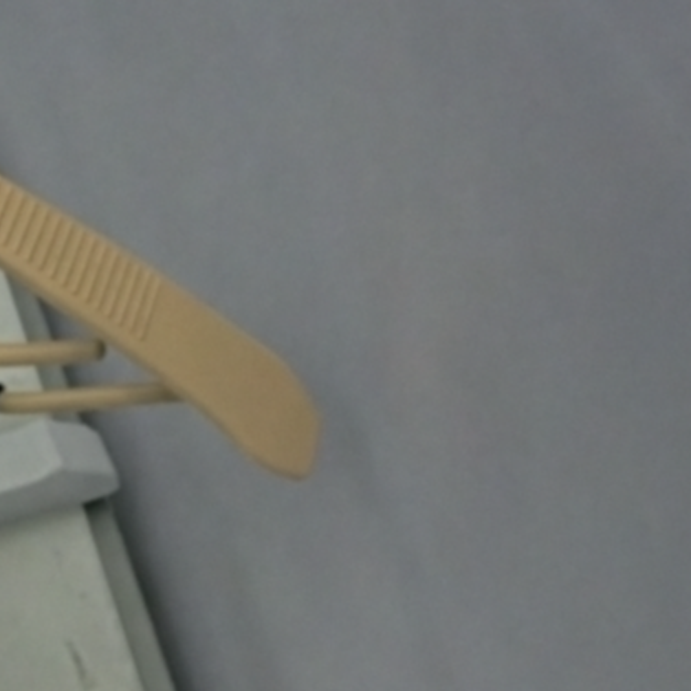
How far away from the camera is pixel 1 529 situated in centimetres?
74.4

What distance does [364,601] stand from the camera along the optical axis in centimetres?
51.6

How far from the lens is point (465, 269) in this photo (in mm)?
385

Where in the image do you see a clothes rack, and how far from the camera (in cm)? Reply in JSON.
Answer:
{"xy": [7, 487], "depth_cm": 73.3}

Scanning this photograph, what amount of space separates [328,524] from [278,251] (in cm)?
7.5

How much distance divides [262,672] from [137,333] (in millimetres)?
233

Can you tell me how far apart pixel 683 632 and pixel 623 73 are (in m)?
0.092

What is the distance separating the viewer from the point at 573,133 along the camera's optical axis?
0.319 metres

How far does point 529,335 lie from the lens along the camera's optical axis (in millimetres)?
360

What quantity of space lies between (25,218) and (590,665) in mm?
147

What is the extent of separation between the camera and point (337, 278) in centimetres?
47.6

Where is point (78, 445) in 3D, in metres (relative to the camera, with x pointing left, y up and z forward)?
(0.102, -0.038, 0.752)

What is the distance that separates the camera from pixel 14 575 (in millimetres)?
730

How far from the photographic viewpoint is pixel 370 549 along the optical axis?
50.1 centimetres

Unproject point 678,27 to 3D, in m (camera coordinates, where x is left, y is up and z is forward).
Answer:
(-0.046, 0.044, 0.276)
